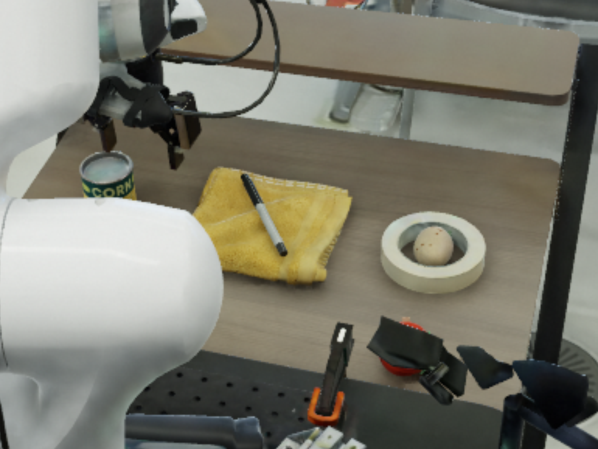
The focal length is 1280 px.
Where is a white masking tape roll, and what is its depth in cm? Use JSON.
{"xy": [410, 227], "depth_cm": 146.9}
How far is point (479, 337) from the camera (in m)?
1.352
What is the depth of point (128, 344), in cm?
75.3
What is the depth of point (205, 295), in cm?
76.0
